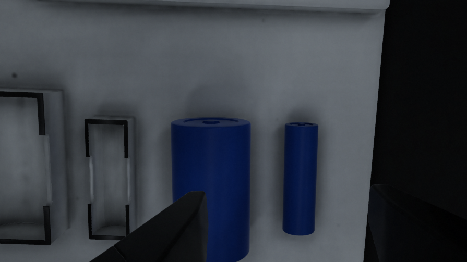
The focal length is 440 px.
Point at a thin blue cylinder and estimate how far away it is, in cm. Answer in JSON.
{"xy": [304, 179], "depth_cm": 19.2}
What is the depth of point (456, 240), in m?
0.075
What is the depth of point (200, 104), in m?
0.200
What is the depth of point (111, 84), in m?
0.198
